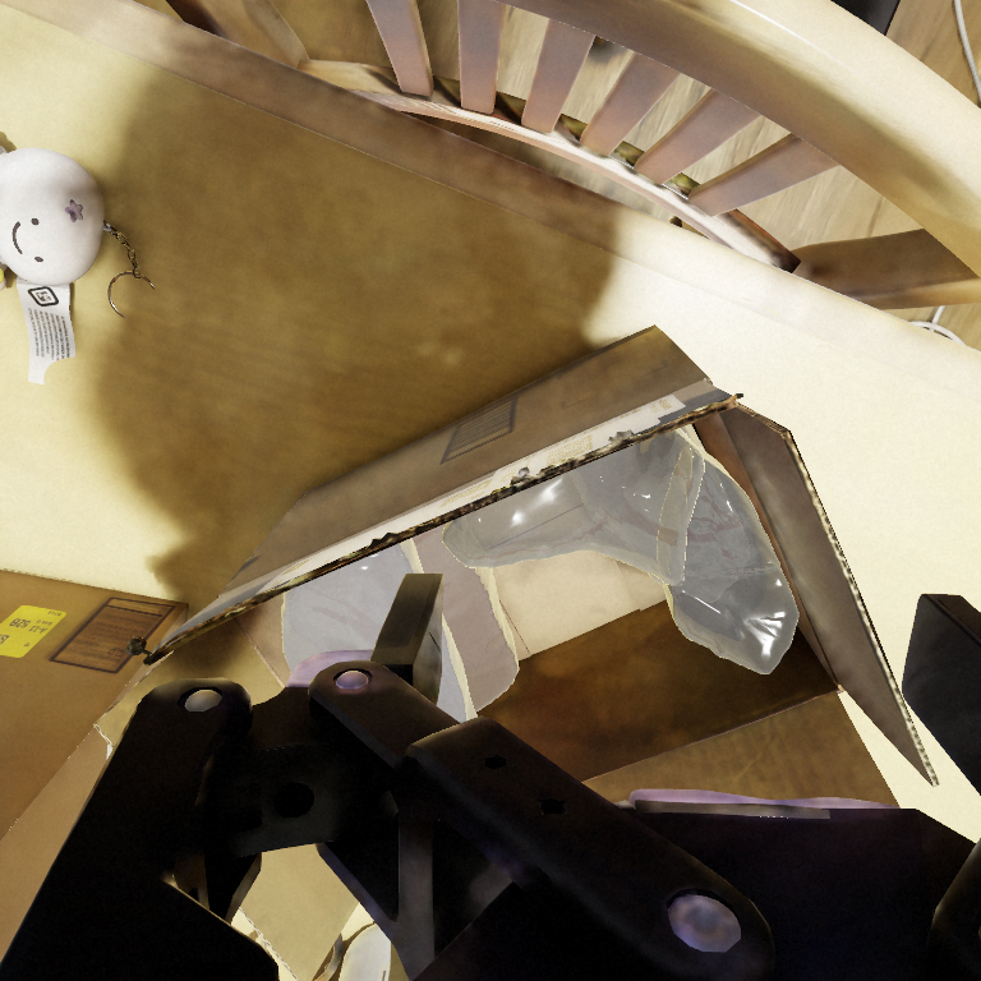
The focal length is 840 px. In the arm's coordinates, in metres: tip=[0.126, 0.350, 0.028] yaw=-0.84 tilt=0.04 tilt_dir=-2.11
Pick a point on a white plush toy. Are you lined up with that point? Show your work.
White plush toy: pixel (56, 196)
Going straight down, the gripper lands at: (612, 451)
Offset right in the image ≈ -0.256 m
Offset up in the image ≈ 0.071 m
Image right, in the arm's axes = (cos(yaw), sin(yaw)) = (cos(-0.84), sin(-0.84)) = (0.667, -0.745)
Image up, in the arm's axes = (-sin(yaw), cos(yaw)) = (0.745, 0.667)
Move = offset right × image right + offset up × image up = -0.256 × (0.667, -0.745) + 0.071 × (0.745, 0.667) = (-0.118, 0.238) m
New position = tip + move = (0.126, 0.350) + (-0.118, 0.238) = (0.008, 0.588) m
Length of the move = √((-0.118)² + 0.238²) = 0.266 m
Lined up (within 0.02 m)? 0.266 ≥ 0.02, so no
